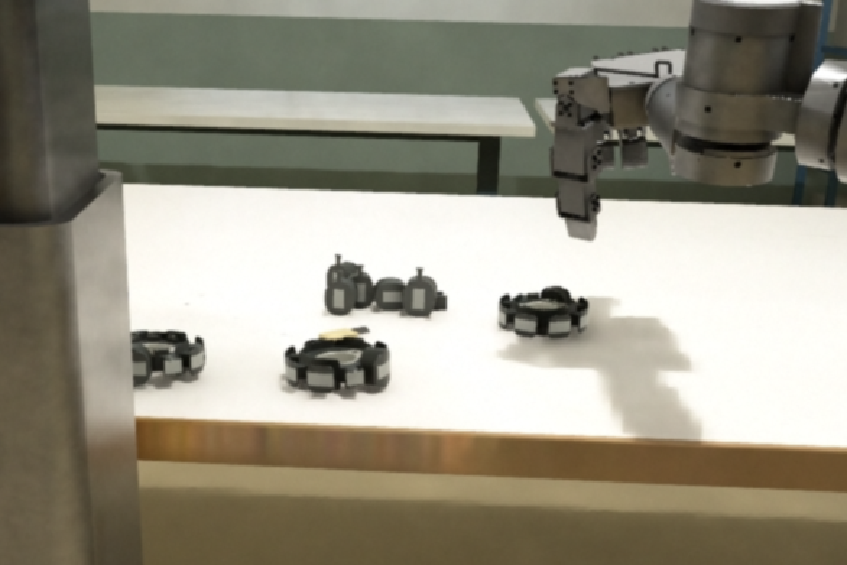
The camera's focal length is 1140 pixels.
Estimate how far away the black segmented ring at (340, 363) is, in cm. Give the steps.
Real size ~ 8.2 cm
Endpoints: (284, 367), (390, 361)
Size in pixels = sqrt((390 - 284)**2 + (367 - 361)**2) = 106 px
Distance = focal length * real size / size in pixels = 1140 * 8.2 / 106 = 88.2 cm
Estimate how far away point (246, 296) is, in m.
1.149
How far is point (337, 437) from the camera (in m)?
0.816
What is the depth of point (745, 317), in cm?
112.2
